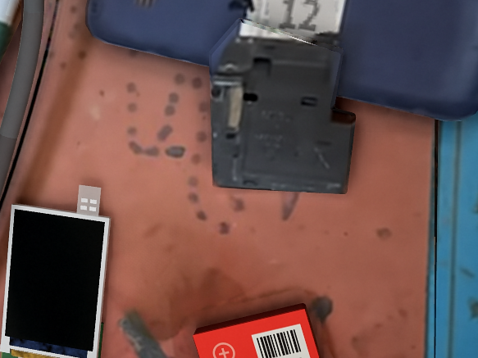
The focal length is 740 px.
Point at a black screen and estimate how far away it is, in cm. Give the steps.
Position in the image: (74, 264)
Endpoints: (49, 355), (61, 209)
Size in the image = √((61 - 49)² + (355 - 209)²) = 146 px
Actual size ≈ 4.7 cm
Depth = focal length · actual size / size in the image = 740 · 4.7 / 146 = 23.8 cm
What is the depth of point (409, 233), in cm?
21.4
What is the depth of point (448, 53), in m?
0.200
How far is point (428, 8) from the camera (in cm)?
19.9
